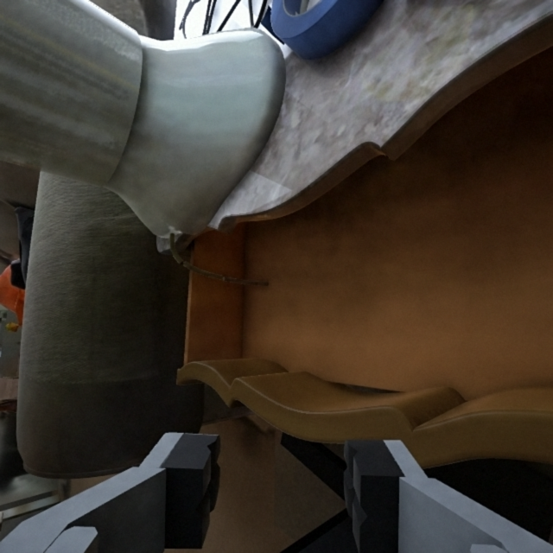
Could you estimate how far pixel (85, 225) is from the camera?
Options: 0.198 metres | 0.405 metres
0.405 metres
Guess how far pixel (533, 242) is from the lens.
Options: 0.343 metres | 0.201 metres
0.201 metres
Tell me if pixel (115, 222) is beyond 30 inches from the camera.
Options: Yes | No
No
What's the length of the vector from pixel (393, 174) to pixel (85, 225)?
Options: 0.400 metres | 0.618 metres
0.400 metres
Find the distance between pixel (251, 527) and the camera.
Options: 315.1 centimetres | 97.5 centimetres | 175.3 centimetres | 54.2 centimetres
97.5 centimetres
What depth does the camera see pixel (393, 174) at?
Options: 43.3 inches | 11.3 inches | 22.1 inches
11.3 inches
